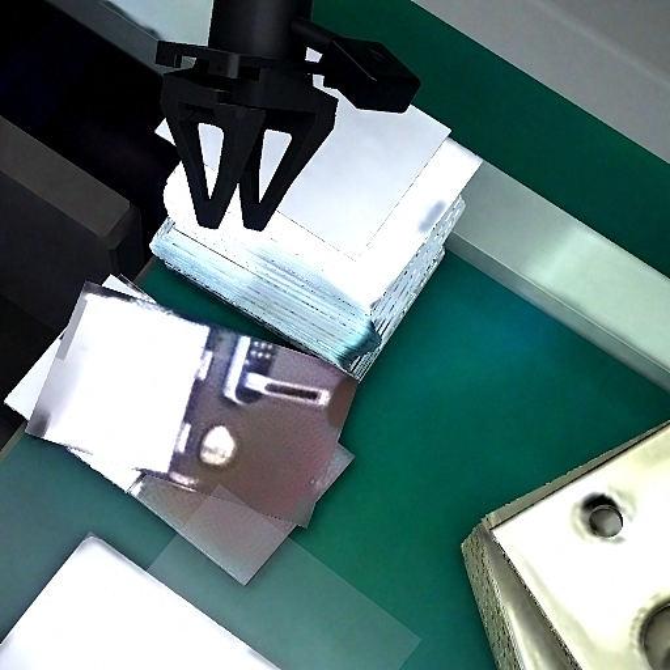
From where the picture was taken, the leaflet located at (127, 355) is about 1.6m away.
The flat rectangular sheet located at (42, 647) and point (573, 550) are 0.3m apart.
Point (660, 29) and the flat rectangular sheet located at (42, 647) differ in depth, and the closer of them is point (660, 29).
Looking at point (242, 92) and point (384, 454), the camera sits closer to point (242, 92).
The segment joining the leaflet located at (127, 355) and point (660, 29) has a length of 0.9m.
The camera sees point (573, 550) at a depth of 1.5m.
